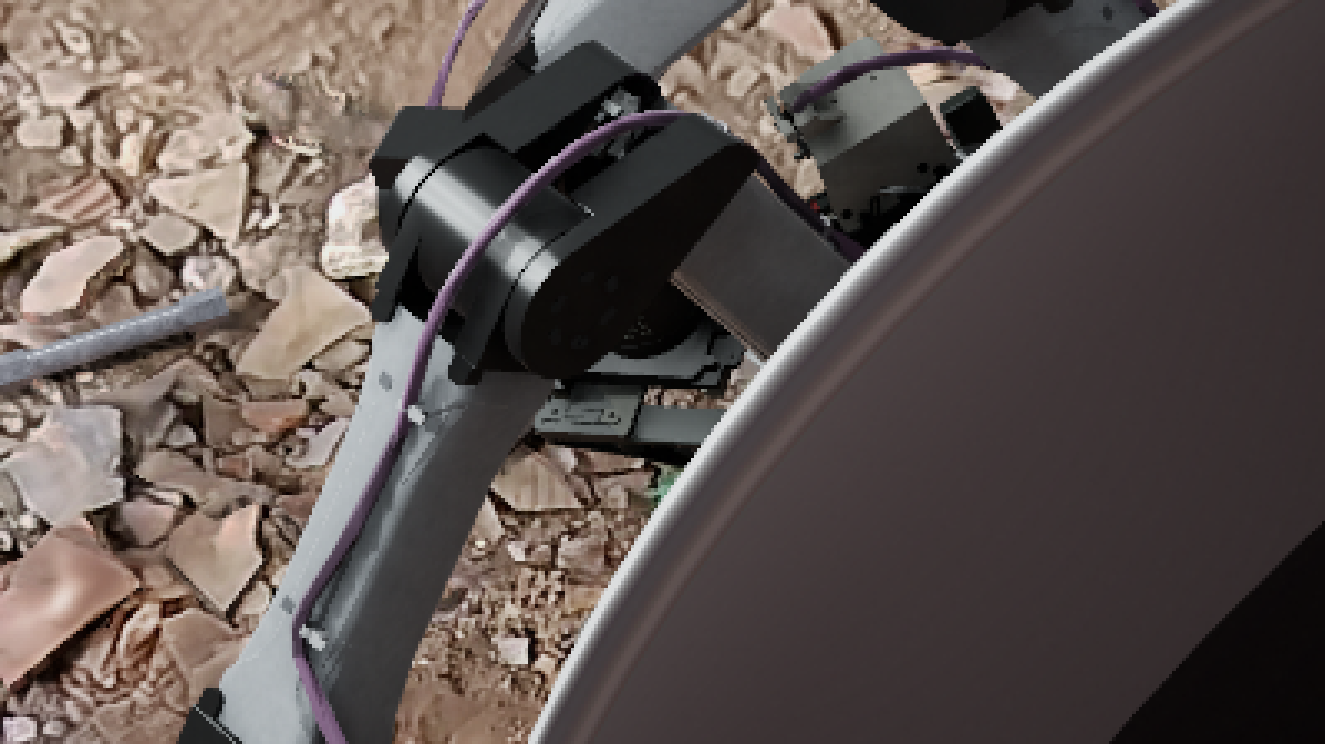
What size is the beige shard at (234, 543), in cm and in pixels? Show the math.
Physical span ≈ 4.8 cm
Opposite edges: (192, 585), (260, 518)
Span in the image = √((260 − 192)² + (585 − 518)²) = 95 px
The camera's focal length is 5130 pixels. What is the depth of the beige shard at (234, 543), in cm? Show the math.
Distance = focal length × physical span ÷ span in the image = 5130 × 4.8 ÷ 95 = 259.2 cm
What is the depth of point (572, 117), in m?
2.073
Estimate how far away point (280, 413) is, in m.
2.580
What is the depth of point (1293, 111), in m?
1.497
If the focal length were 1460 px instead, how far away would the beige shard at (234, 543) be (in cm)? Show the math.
Distance = focal length × physical span ÷ span in the image = 1460 × 4.8 ÷ 95 = 73.8 cm
